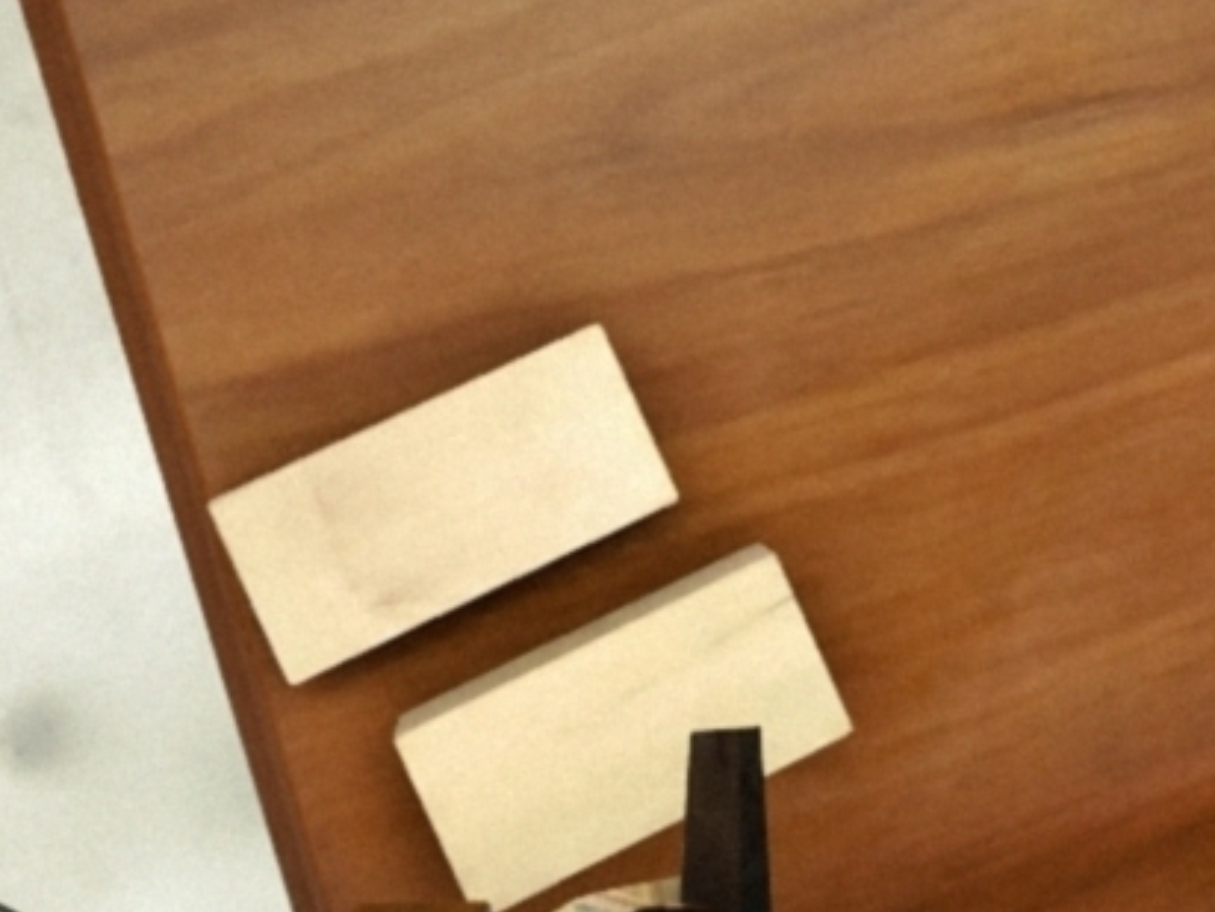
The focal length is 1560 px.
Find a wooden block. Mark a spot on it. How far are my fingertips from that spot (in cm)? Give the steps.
Where the fingertips would meet: at (1052, 779), depth: about 16.5 cm
Wooden block: at (488, 760), depth: about 22.1 cm
Forward = object depth - fingertip depth = 22.1 - 16.5 = 5.6 cm
Right of the fingertips: about -6.9 cm
Down from the fingertips: about 1.5 cm
Distance = sqrt(forward^2 + right^2 + down^2) = sqrt(5.6^2 + (-6.9)^2 + 1.5^2) = 9.0 cm
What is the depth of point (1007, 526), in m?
0.249
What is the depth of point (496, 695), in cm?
22.1
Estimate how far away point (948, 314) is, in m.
0.250
